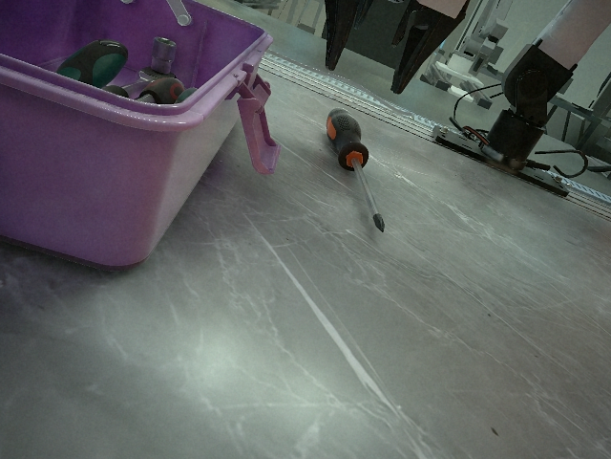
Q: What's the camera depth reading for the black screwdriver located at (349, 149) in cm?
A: 35.8 cm
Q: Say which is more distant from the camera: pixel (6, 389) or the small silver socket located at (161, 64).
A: the small silver socket located at (161, 64)
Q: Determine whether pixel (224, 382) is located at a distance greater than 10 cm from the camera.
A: yes
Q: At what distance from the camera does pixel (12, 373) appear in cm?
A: 12.8 cm
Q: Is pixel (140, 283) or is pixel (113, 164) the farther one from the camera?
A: pixel (140, 283)
